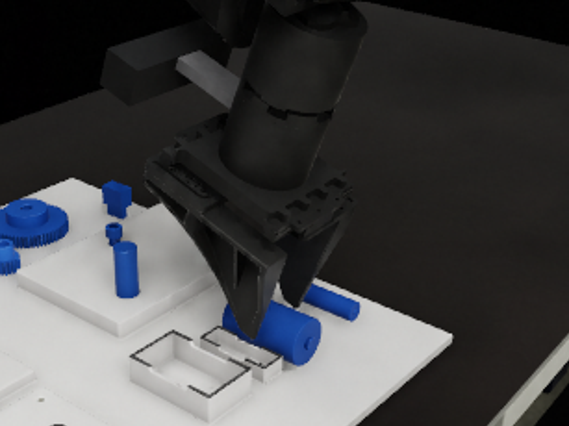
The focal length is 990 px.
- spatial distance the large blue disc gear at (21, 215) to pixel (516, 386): 39.3 cm.
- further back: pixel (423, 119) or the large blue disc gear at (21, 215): Pixel (423, 119).
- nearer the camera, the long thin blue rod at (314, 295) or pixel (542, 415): The long thin blue rod at (314, 295).
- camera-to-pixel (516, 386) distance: 63.3 cm.
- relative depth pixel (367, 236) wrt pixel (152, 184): 21.3 cm.
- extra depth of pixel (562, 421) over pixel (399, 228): 113.0 cm.
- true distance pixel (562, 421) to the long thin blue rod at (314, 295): 142.4 cm.
